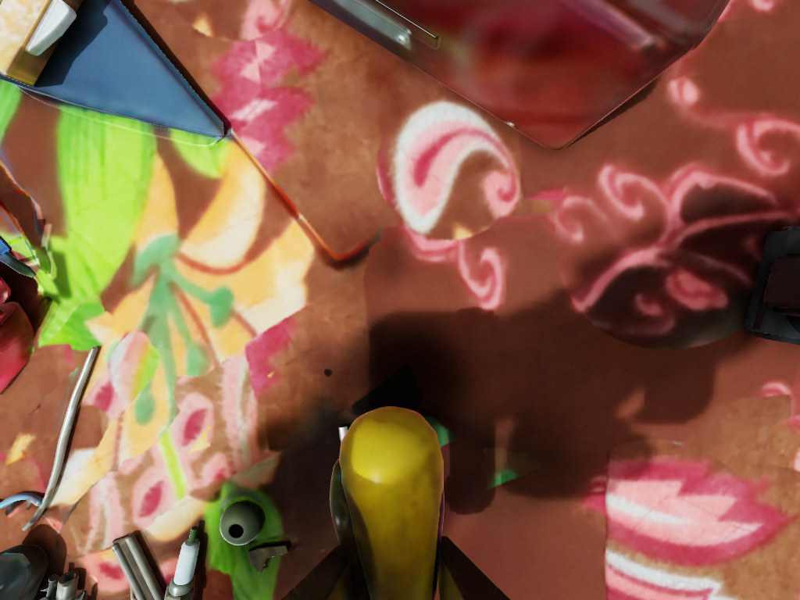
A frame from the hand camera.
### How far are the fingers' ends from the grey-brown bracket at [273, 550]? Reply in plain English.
The grey-brown bracket at [273, 550] sits 5.1 in from the gripper's fingertips.

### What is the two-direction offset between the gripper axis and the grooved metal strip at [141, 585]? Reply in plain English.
Lining up the fingers on the grooved metal strip at [141, 585] means moving them 6.4 in to the left and 3.7 in down.

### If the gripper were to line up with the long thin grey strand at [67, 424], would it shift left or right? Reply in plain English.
In this image, the long thin grey strand at [67, 424] sits on the gripper's left.

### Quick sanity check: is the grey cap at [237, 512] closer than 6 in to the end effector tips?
yes

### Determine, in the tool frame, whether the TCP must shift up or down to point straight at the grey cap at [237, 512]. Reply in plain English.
To aim directly at the grey cap at [237, 512], the end effector must shift, in its own frame, down.

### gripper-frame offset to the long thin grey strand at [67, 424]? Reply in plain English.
The hand-frame displacement from the fingertips to the long thin grey strand at [67, 424] is 7.8 in to the left, 0.5 in up and 3.0 in forward.

